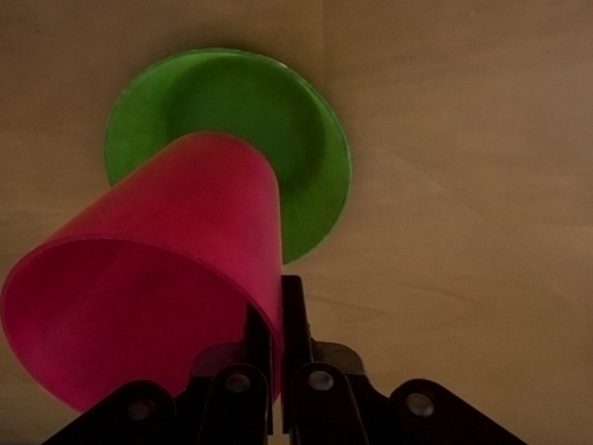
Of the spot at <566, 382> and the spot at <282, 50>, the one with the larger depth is the spot at <566, 382>.
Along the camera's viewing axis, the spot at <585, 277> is 28.2 centimeters out.
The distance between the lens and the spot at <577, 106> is 22.2 centimeters.
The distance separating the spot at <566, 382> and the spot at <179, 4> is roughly 35.7 centimeters.
